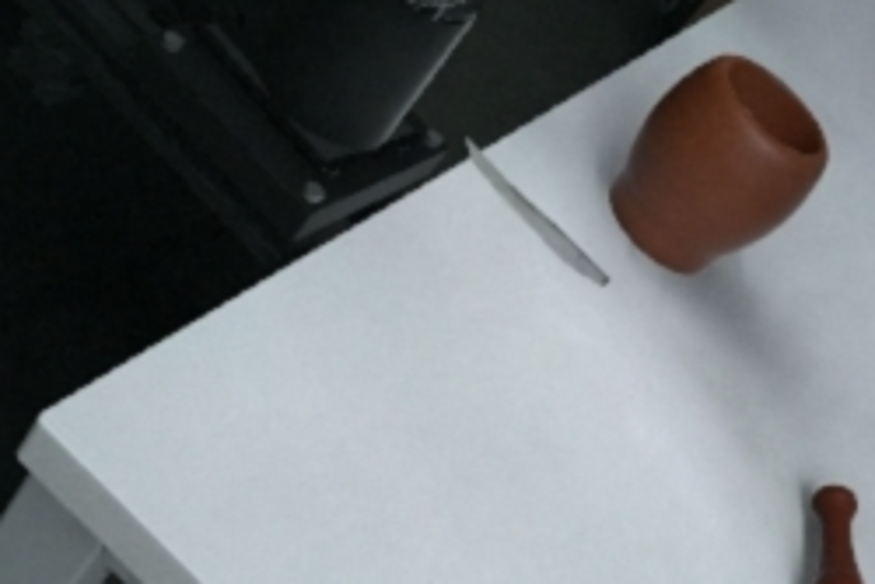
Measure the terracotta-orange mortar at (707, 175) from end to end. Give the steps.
True size ≈ 13.1 cm
Opposite edges: (637, 246), (792, 91)
Size in the image = sqrt((792 - 637)^2 + (246 - 91)^2) = 219 px
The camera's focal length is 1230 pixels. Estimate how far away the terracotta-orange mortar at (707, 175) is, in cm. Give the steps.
Distance from the camera = focal length * true size / size in the image = 1230 * 13.1 / 219 = 73.6 cm
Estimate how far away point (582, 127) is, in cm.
78.5
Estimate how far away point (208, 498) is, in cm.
44.6
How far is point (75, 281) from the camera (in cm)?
114.6
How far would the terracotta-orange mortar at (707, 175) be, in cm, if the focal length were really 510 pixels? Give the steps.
Distance from the camera = focal length * true size / size in the image = 510 * 13.1 / 219 = 30.5 cm
